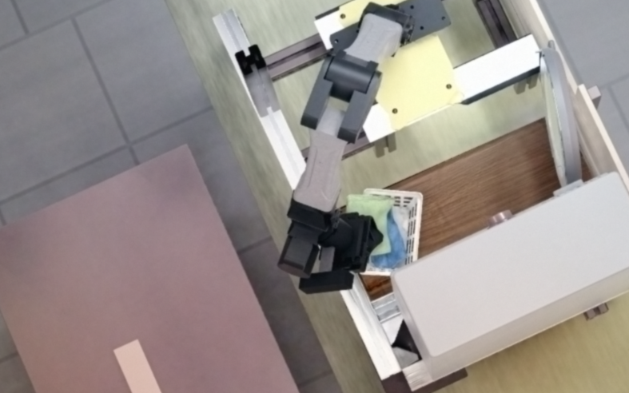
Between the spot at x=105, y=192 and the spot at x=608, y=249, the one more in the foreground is the spot at x=608, y=249.
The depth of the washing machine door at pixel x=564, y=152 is 3.82 m.
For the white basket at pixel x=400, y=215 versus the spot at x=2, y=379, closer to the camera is the white basket at pixel x=400, y=215.
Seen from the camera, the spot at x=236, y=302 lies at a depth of 4.26 m.
